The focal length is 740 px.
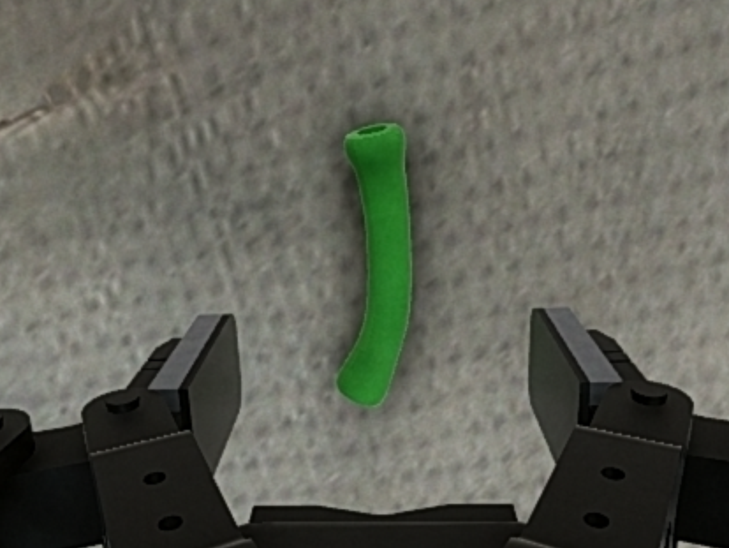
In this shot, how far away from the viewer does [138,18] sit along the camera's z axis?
0.194 m

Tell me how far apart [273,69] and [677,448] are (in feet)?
0.486

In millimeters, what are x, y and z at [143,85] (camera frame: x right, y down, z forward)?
(-60, -51, 198)

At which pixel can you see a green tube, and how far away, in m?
(375,187), 0.194 m

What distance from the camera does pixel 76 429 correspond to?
0.114m

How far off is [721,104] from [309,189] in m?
0.114

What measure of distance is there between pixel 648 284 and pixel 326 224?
0.310 ft

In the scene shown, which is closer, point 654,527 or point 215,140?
point 654,527

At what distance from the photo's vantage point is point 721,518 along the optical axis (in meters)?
0.103

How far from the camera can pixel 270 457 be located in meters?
0.233

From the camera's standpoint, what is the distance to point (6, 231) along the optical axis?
21.1 cm

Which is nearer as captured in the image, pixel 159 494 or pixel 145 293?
pixel 159 494

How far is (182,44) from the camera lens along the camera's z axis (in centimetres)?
19.6

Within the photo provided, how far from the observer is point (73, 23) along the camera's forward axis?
195mm

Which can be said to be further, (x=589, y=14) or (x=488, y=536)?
(x=589, y=14)

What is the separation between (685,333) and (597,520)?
0.161 meters

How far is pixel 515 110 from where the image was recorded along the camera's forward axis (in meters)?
0.200

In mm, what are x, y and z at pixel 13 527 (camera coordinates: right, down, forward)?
(-50, 36, 104)
